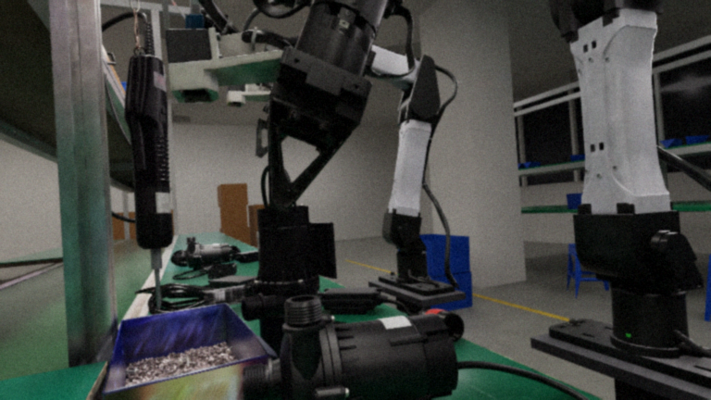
Checking: how far is pixel column 419, row 273 from my camera right now, in metres? Answer: About 0.805 m
please estimate depth for the black pump at column 212, row 254
Give it in metres. Answer: About 1.280 m
How much distance separates the camera from the black cable at column 476, row 365, in metres? Answer: About 0.340 m
Pixel column 71, row 221 vs pixel column 263, row 78, which is nearer the lens? Answer: Pixel column 263, row 78
Give the 3D distance separating the black pump at column 212, row 254 and the black cable at column 476, row 365. Give it in metres. Answer: About 1.096 m
quick q: pixel column 56, row 280 under 0.8 m from the cam? Answer: Nope
Kindly provide the distance between pixel column 71, row 221 and pixel column 263, row 78. Give it in metres. Answer: About 0.262 m
Which is at a greater distance from the camera, pixel column 111, row 276 or pixel column 235, row 80? Answer: Pixel column 111, row 276
